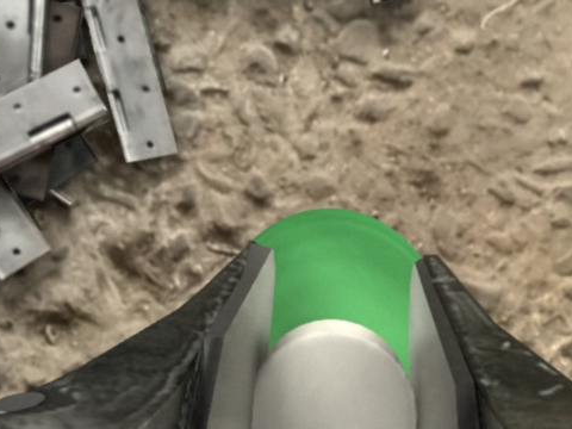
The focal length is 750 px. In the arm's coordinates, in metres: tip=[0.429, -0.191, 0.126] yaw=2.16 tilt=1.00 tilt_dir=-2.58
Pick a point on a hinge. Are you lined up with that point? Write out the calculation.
Hinge: at (124, 53)
Going straight down, the gripper lands at: (332, 249)
Offset right in the image ≈ -0.129 m
Offset up in the image ≈ 0.120 m
Image right, in the arm's axes = (cos(yaw), sin(yaw)) = (cos(2.16), sin(2.16)) = (-0.556, 0.831)
Image up, in the arm's axes = (-sin(yaw), cos(yaw)) = (-0.831, -0.556)
Move = offset right · image right + offset up · image up = -0.129 · (-0.556, 0.831) + 0.120 · (-0.831, -0.556) = (-0.028, -0.174) m
Goal = tip + move = (0.429, -0.191) + (-0.028, -0.174) = (0.401, -0.365) m
Distance to move = √((-0.028)² + (-0.174)²) = 0.176 m
Lined up (within 0.02 m)? 0.176 ≥ 0.02, so no
